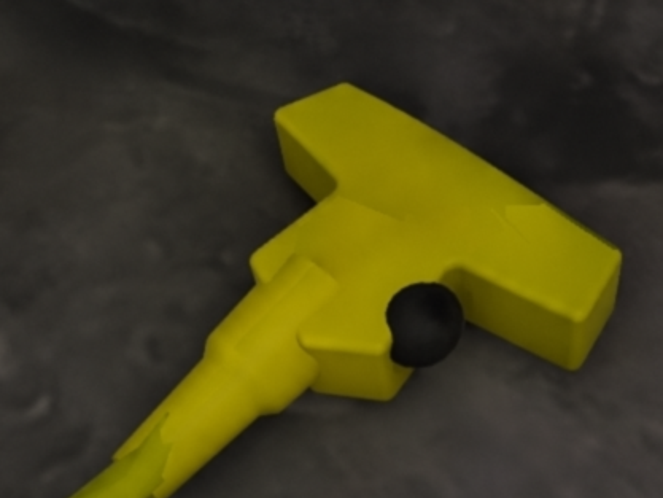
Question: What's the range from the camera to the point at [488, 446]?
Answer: 28.0 centimeters

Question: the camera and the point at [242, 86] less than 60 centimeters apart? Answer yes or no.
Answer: yes

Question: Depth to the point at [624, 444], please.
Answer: 27.5 centimeters

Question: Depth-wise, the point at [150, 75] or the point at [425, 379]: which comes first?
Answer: the point at [425, 379]

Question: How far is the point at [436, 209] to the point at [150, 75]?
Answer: 13.1 centimeters

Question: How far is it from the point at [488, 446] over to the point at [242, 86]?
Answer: 15.2 centimeters

